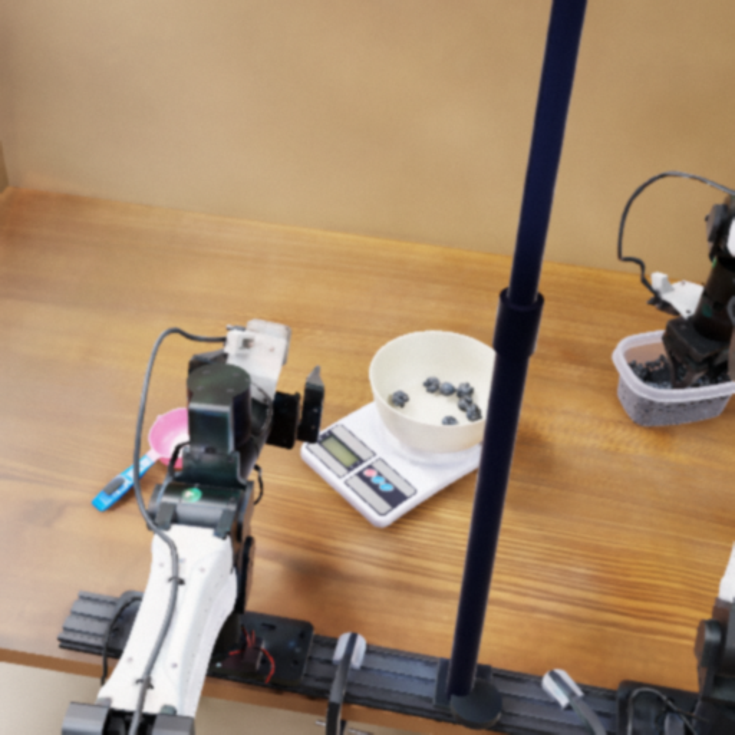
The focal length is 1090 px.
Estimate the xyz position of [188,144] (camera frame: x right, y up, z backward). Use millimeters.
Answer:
(-267, 333, -1628)

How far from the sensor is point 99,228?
64.89 inches

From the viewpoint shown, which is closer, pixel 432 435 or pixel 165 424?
pixel 432 435

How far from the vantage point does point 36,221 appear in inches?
65.13

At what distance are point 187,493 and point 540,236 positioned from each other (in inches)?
16.24

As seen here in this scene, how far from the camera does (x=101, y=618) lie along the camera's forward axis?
1101 mm

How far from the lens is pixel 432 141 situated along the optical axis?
5.107ft

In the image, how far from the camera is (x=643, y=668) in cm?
110.5

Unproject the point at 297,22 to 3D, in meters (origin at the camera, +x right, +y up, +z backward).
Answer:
(-0.094, 0.468, -1.479)

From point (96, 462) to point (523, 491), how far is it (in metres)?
0.502

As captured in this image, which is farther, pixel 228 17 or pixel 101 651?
pixel 228 17

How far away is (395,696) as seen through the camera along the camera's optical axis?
1.044 meters

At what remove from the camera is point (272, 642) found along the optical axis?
3.516 feet

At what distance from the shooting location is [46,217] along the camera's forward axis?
5.460 ft

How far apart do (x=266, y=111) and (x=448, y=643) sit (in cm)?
82.7

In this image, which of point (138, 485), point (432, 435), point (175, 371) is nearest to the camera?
point (138, 485)

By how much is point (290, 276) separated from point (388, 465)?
1.377ft

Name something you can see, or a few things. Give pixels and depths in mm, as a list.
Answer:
- clear plastic container [648,350]: 1408 mm
